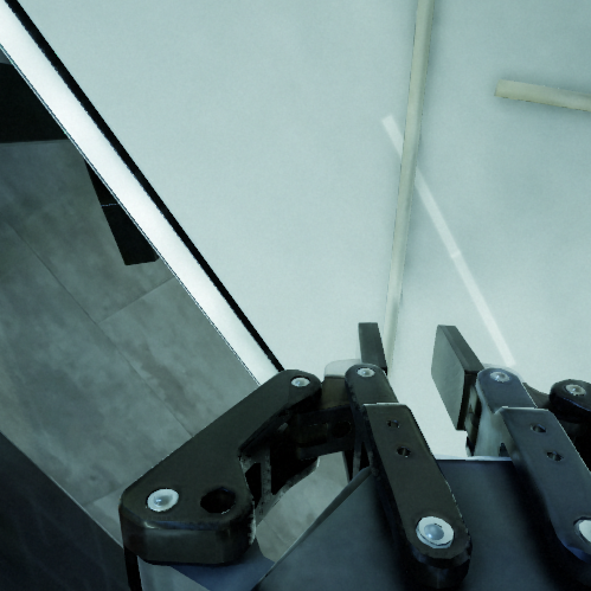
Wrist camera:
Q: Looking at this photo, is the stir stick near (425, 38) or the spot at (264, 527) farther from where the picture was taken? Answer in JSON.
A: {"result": "spot at (264, 527)"}
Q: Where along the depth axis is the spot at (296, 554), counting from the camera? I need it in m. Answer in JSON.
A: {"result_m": 0.072}
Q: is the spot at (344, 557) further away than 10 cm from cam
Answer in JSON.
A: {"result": false}
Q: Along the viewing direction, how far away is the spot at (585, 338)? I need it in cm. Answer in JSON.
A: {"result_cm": 21.7}
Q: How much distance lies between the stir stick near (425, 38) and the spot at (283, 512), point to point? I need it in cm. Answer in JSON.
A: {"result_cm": 146.0}
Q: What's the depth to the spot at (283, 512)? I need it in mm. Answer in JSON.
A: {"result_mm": 1401}
